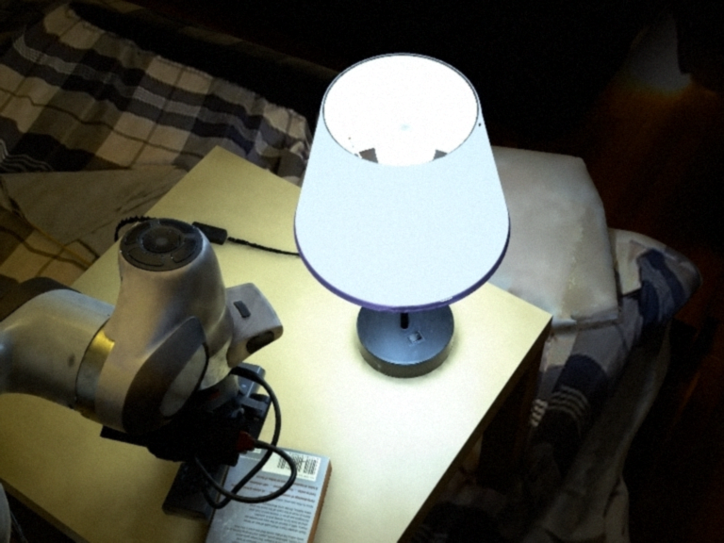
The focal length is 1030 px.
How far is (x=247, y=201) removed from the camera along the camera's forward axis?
142.7 centimetres

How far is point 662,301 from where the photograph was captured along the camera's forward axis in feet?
5.970

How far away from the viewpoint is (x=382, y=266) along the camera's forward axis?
0.984m

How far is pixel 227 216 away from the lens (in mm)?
1411

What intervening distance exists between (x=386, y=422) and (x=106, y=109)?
115.1 cm

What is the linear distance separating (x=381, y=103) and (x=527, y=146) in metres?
1.932

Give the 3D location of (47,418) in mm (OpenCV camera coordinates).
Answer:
(-376, 175, 1228)

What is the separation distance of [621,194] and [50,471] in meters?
2.009

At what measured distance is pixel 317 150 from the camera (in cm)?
96.7

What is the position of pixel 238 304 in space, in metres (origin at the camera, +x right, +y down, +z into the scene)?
(-0.120, 0.032, 0.995)

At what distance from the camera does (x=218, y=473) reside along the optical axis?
109.5 cm

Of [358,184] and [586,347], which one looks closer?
[358,184]

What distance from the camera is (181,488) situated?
108.4 centimetres

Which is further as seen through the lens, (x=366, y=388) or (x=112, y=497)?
(x=366, y=388)

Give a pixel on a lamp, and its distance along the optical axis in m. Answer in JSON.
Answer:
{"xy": [446, 232], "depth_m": 0.965}

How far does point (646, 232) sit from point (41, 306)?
2151 millimetres

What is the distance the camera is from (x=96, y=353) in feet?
2.729
